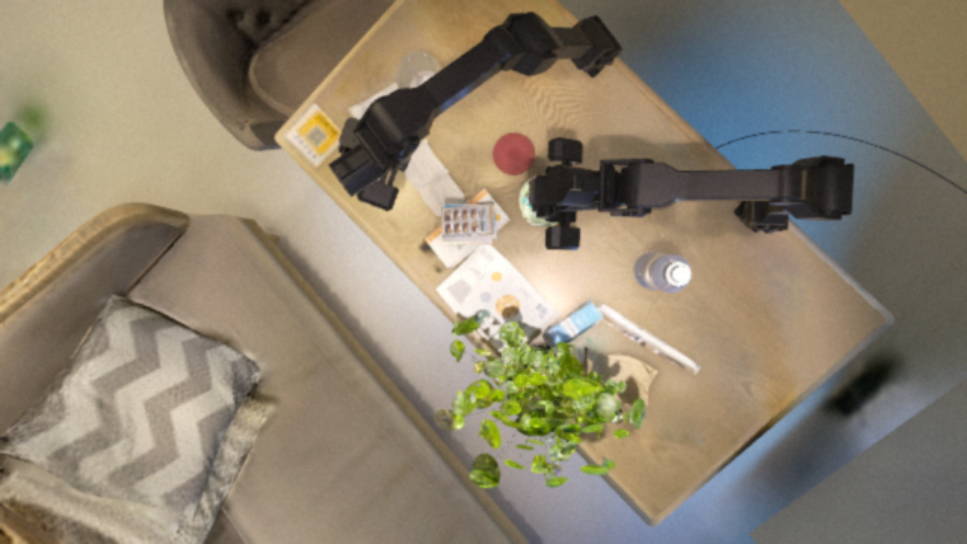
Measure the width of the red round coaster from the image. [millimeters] Approx. 88 mm
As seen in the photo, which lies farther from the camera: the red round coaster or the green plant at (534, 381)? The red round coaster
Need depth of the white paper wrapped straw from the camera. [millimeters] Approx. 1159 mm
